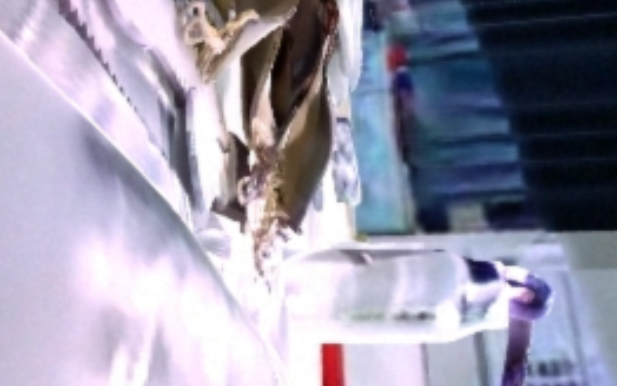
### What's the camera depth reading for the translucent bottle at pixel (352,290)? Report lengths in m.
0.725 m

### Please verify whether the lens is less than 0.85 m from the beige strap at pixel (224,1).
yep

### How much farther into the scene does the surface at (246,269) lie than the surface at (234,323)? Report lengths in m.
0.151 m

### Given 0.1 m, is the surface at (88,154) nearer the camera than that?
nope

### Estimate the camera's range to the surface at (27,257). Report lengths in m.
0.201 m

